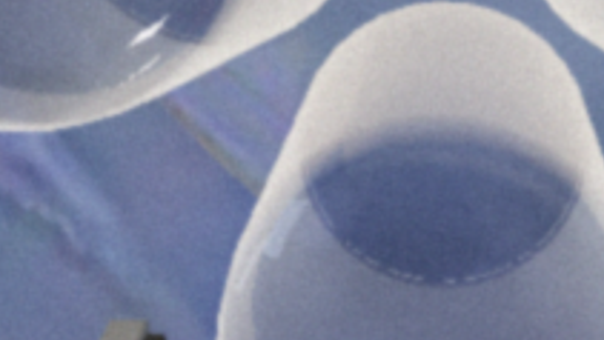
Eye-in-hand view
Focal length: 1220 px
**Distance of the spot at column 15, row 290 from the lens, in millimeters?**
Estimated at 205 mm.

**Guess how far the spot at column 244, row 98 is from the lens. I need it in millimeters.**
Roughly 268 mm.

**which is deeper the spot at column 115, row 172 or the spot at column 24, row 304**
The spot at column 115, row 172 is farther.

